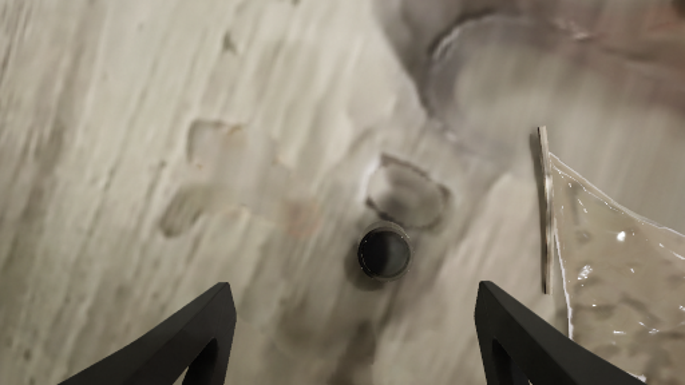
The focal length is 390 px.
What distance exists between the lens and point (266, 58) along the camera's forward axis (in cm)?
18.4

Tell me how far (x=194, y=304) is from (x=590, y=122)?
0.588 feet

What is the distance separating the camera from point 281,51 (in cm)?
18.4

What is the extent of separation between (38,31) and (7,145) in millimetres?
58

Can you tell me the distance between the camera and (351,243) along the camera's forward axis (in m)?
0.188

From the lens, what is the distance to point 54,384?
0.664 ft

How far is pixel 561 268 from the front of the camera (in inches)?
7.19

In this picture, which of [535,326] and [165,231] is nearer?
[535,326]

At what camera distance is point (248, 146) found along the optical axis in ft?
0.616

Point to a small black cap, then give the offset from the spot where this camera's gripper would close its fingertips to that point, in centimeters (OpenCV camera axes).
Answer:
(376,257), offset (1.2, -0.1, 6.1)

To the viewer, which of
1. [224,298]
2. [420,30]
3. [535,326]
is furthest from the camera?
[420,30]

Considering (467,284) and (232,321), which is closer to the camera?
(232,321)

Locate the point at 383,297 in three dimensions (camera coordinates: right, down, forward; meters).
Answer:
(0.020, 0.050, 0.189)

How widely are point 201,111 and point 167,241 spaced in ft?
0.215

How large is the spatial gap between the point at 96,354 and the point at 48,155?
0.103 meters

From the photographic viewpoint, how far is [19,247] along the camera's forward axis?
0.651 ft

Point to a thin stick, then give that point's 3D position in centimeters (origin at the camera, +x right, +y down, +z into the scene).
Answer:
(547,167), at (9.0, -1.1, 17.3)

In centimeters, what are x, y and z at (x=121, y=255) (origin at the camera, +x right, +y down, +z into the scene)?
(-11.0, 3.2, 19.5)

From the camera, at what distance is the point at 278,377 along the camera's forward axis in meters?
0.195
